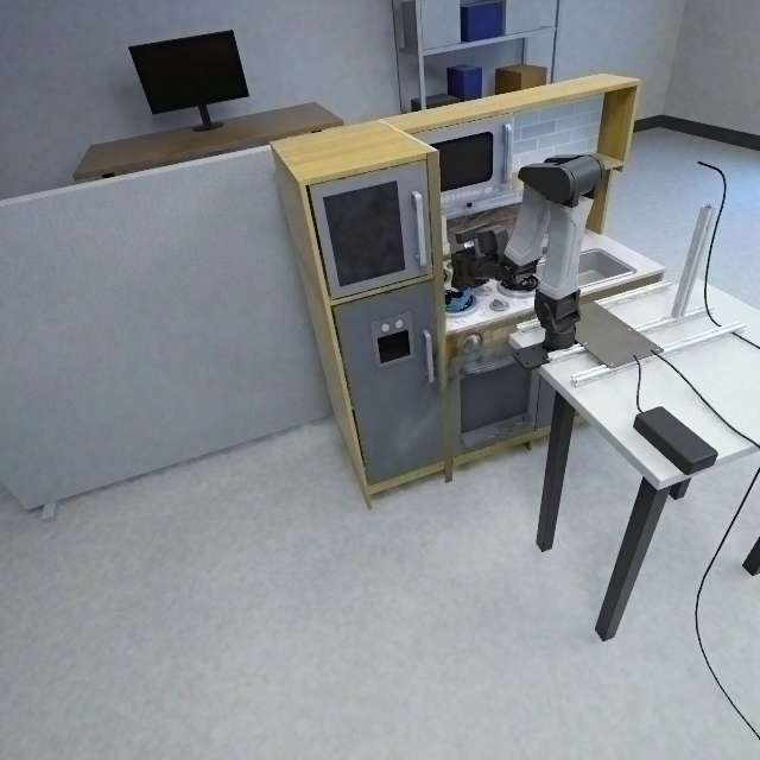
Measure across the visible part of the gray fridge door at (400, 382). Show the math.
True size: about 25.6 cm
Endpoints: (350, 393), (439, 375)
Size in pixels = sqrt((439 - 350)^2 + (393 - 375)^2) = 91 px
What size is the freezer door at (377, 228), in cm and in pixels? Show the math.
True size: about 25.6 cm
Endpoints: (366, 172), (389, 283)
Size in pixels = sqrt((389 - 366)^2 + (283 - 172)^2) = 113 px
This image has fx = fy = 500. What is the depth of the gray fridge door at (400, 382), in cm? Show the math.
Distance from the camera = focal length * true size / size in pixels = 500 * 25.6 / 91 = 140.7 cm
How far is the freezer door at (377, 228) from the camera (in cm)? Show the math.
Distance from the camera = focal length * true size / size in pixels = 500 * 25.6 / 113 = 113.3 cm
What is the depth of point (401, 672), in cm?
125.0
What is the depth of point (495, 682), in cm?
120.9
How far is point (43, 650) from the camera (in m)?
1.41
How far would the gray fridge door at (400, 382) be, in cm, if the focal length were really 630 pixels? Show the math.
Distance from the camera = focal length * true size / size in pixels = 630 * 25.6 / 91 = 177.2 cm
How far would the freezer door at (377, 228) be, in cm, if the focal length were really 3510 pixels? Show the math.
Distance from the camera = focal length * true size / size in pixels = 3510 * 25.6 / 113 = 795.2 cm
